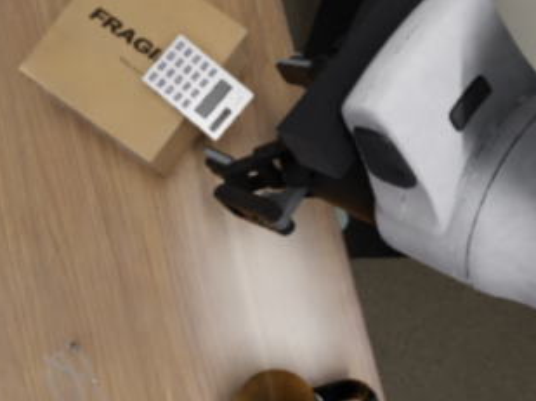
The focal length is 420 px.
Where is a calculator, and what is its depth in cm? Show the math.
Pixel: (221, 98)
Edges: (159, 56), (235, 119)
Size in pixels = sqrt((235 - 159)^2 + (119 - 56)^2) = 99 px
Actual size ≈ 8.8 cm
Distance from the camera = focal length * actual size / size in pixels = 420 * 8.8 / 99 = 37.3 cm
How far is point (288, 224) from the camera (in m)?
0.258
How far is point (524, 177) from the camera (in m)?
0.147
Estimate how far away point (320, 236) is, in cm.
44.8
